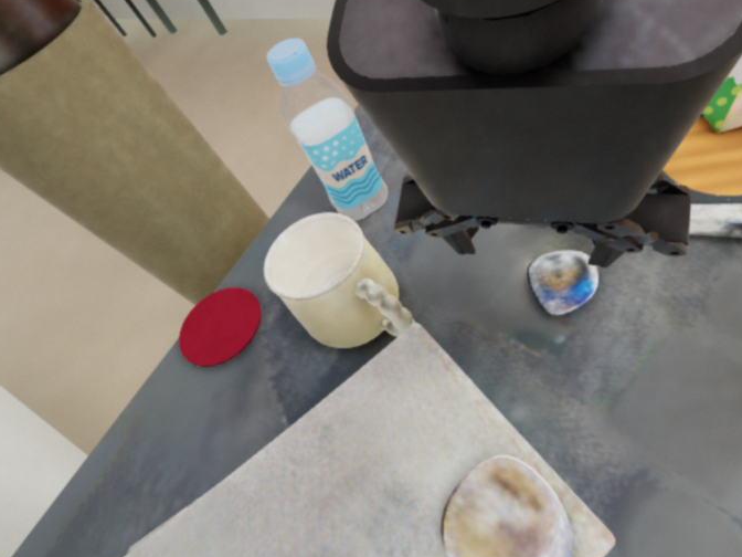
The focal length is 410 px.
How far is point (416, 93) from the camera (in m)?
0.099
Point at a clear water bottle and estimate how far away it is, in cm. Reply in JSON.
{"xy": [318, 104], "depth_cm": 32.5}
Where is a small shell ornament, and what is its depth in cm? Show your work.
Pixel: (489, 532)
Endpoints: (440, 529), (570, 529)
Span in the image = 570 - 440 = 130 px
Actual span: about 5.9 cm
Depth = focal length * actual span / span in the image = 410 * 5.9 / 130 = 18.6 cm
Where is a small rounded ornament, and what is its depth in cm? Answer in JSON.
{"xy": [558, 270], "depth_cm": 34.3}
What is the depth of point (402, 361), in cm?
25.0
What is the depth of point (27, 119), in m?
0.310
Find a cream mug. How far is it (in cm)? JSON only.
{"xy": [352, 272], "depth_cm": 28.7}
